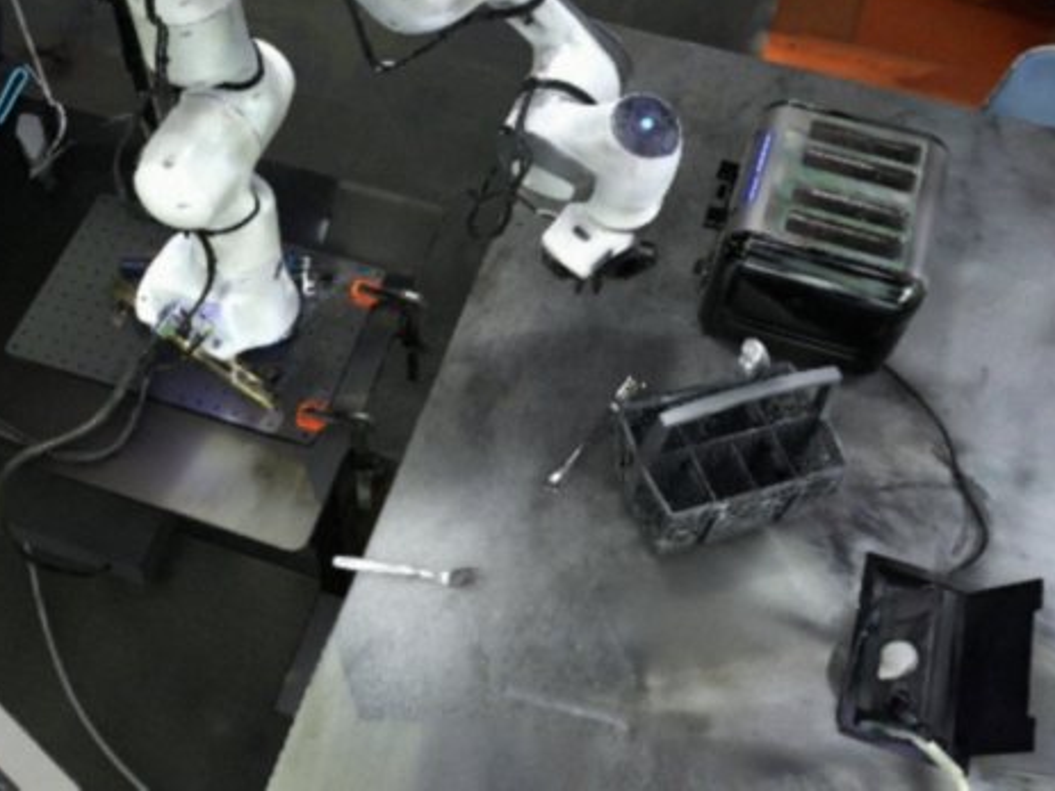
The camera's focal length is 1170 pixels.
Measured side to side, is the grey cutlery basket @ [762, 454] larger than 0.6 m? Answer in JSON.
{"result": false}
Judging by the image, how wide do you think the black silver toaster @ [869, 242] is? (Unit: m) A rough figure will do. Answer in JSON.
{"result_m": 0.3}
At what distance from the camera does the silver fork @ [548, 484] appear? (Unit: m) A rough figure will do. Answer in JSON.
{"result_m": 1.4}
